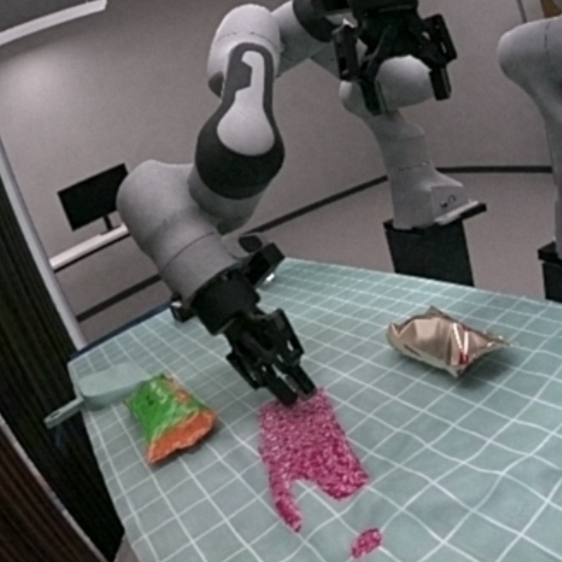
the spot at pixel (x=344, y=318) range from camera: 31 inches
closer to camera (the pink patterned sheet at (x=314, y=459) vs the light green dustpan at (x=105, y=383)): The pink patterned sheet
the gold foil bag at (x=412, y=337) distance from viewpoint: 22 inches
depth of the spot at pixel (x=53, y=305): 56 inches
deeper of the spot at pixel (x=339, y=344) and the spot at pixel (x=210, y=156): The spot at pixel (x=339, y=344)
